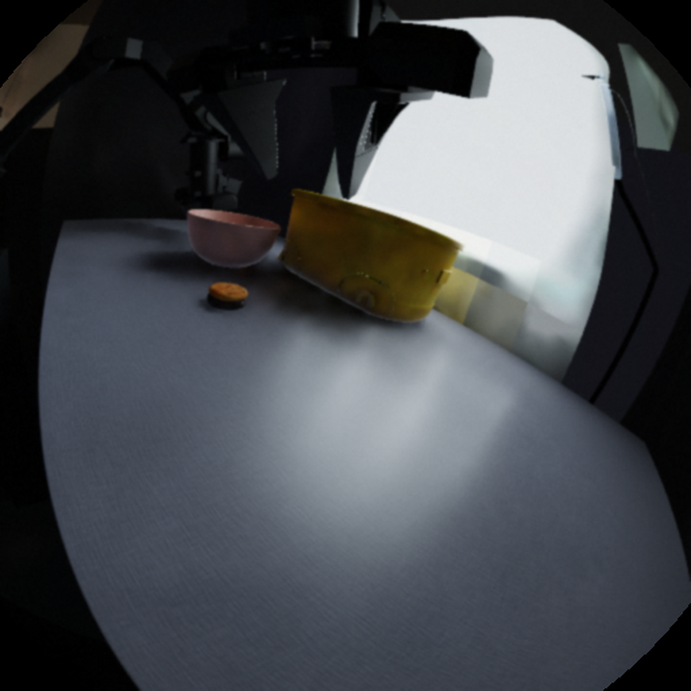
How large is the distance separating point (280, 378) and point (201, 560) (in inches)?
5.71

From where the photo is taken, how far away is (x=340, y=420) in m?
0.197

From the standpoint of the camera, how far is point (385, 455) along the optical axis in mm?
178

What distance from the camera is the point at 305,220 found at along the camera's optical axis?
0.412m

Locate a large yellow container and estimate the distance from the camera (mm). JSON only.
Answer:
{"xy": [338, 235], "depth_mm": 382}

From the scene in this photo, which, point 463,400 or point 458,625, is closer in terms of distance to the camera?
point 458,625

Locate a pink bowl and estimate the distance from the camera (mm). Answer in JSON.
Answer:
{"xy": [223, 242], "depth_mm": 354}

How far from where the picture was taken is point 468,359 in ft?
1.249

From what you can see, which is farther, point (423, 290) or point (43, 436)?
point (423, 290)

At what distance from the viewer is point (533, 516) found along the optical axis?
0.500ft

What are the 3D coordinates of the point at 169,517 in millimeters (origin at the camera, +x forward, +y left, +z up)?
(98, 76, -75)

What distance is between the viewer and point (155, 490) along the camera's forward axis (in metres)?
0.106

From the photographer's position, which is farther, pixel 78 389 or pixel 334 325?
pixel 334 325

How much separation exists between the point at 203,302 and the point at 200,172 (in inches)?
13.41

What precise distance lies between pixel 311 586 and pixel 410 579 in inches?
1.83

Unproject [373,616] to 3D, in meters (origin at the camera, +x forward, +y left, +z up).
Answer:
(0.085, -0.011, -0.110)

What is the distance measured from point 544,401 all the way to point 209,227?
0.503m

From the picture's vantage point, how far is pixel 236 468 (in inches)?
5.34

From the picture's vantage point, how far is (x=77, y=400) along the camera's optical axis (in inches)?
4.90

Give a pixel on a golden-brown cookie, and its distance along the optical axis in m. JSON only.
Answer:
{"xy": [220, 293], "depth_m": 0.283}
